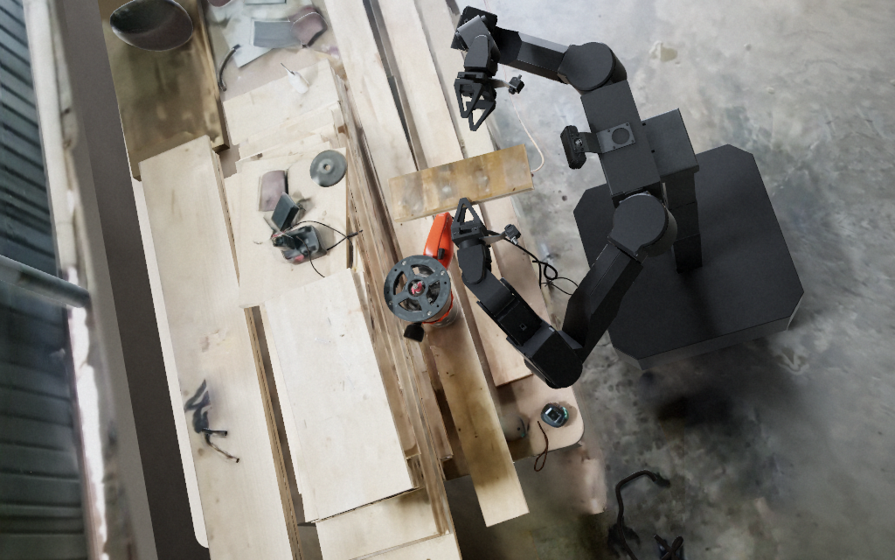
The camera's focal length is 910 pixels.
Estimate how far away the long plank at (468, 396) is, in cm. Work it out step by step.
True span ~ 11.1 cm
Opposite edges: (448, 404), (489, 390)
Span in the image = sqrt((489 - 448)**2 + (404 - 390)**2) = 43 px
Distance from the camera = focal length * true span / span in the image = 910 * 11.1 / 43 = 234.9 cm
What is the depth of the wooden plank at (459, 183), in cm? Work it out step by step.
True span ~ 31.3 cm
Opposite edges: (390, 201), (529, 166)
Span in the image = sqrt((529 - 390)**2 + (201 - 166)**2) = 143 px
Distance from the camera = focal length * true span / span in the image = 910 * 31.3 / 143 = 199.2 cm
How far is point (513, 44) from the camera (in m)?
2.253
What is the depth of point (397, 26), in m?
2.749
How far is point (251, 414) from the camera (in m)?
2.459
